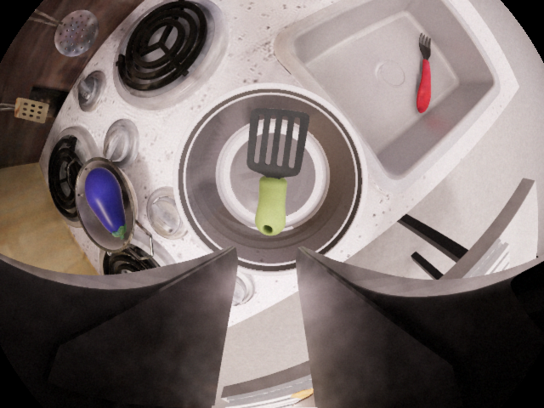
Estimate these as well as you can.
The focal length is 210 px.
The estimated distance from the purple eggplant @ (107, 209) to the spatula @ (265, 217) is 15.2 cm.
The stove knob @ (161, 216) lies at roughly 17.4 cm from the camera.
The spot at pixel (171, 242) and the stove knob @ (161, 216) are 3.9 cm apart.
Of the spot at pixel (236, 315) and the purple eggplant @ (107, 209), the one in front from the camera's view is the purple eggplant @ (107, 209).
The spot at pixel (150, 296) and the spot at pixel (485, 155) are 134.6 cm apart.
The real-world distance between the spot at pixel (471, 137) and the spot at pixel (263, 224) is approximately 24.8 cm.
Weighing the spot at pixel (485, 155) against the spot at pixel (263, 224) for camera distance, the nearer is the spot at pixel (263, 224).
